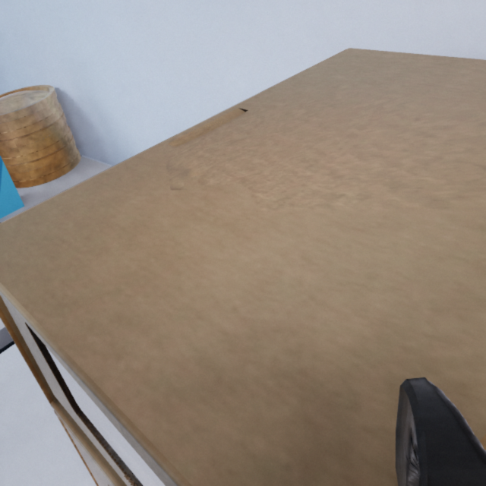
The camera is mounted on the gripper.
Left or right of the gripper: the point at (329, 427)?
left

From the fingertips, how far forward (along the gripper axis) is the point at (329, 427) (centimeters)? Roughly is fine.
approximately 5 cm

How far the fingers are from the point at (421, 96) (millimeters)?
approximately 283 mm

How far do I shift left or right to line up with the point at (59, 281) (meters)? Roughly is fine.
left: 0.13 m

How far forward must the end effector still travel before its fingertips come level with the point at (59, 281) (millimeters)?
approximately 151 mm

